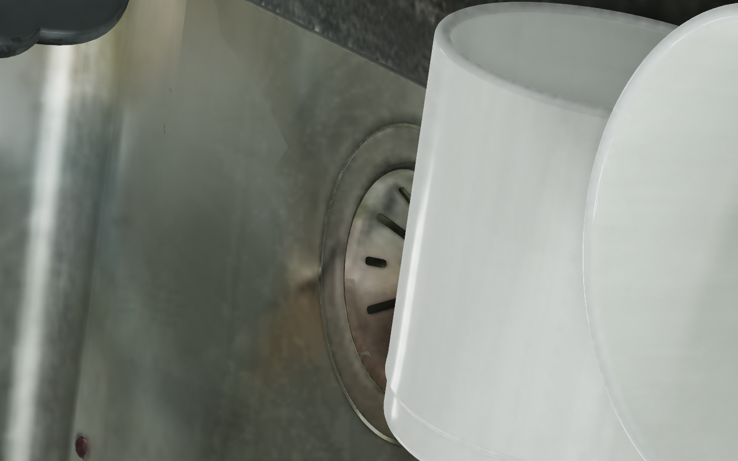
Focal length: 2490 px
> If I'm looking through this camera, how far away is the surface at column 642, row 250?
0.410 meters
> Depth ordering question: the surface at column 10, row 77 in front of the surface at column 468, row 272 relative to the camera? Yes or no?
No
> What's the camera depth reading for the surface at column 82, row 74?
1.089 meters
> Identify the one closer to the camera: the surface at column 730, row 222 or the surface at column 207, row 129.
The surface at column 730, row 222
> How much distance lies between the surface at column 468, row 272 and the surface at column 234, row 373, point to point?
0.534 meters
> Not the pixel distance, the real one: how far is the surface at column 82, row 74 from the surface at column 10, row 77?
0.032 meters
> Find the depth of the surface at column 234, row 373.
1.000 meters
